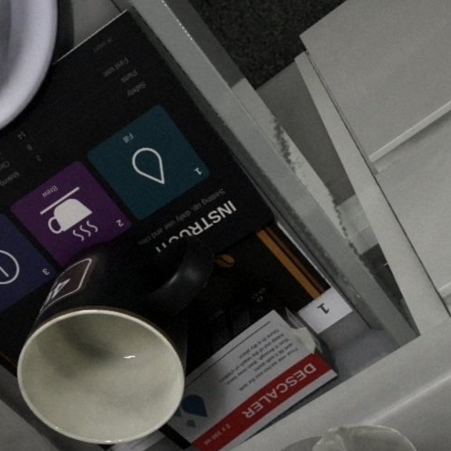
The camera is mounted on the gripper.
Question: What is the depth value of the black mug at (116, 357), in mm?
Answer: 477

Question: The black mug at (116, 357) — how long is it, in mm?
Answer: 122

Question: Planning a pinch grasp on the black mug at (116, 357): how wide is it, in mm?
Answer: 82

